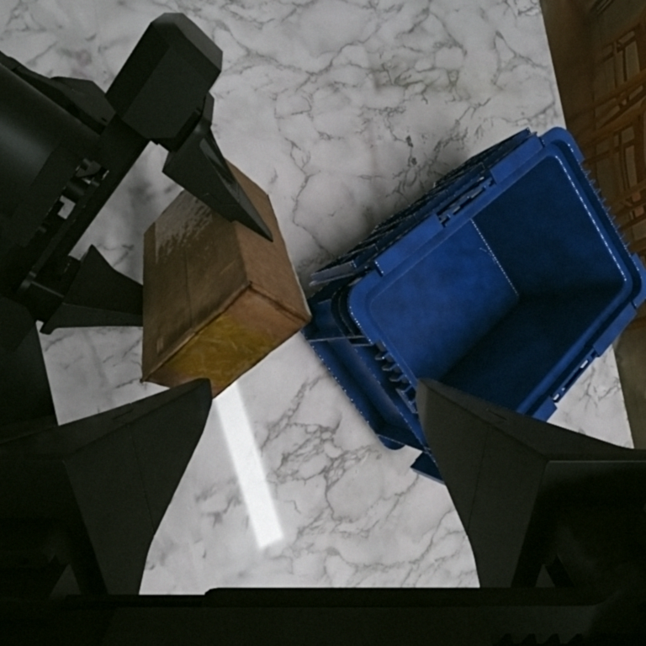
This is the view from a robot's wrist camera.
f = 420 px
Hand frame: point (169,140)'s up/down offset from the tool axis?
up: 3.2 inches
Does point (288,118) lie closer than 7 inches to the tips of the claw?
no
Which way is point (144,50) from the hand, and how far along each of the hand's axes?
left: 2.5 inches, up: 4.4 inches, forward: 2.0 inches
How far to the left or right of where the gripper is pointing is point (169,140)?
left: 2.5 inches
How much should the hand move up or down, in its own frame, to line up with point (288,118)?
up: 4.0 inches
